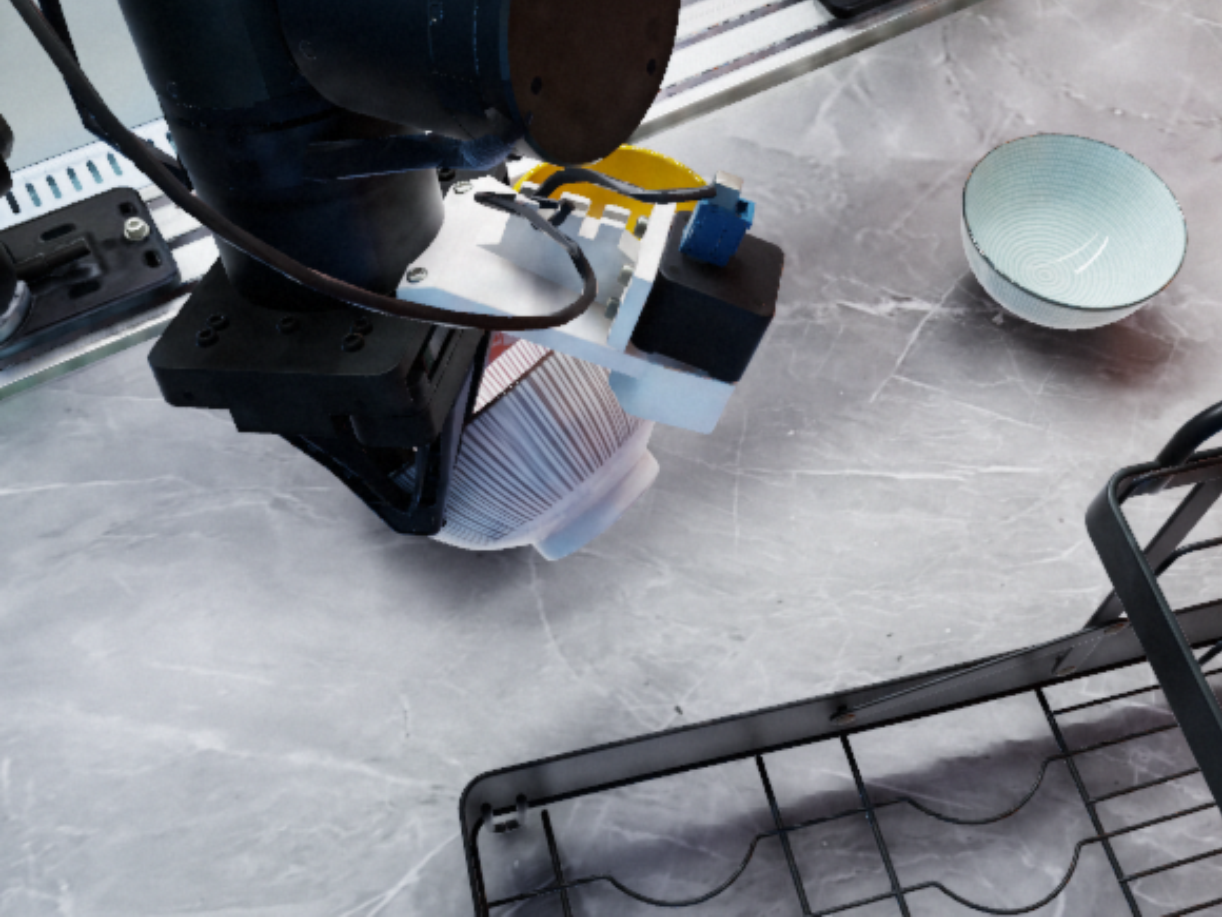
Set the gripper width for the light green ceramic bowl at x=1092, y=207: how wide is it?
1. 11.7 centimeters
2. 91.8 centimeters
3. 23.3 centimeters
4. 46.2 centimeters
1.
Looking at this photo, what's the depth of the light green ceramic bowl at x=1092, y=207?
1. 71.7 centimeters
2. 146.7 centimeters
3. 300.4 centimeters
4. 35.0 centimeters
1.
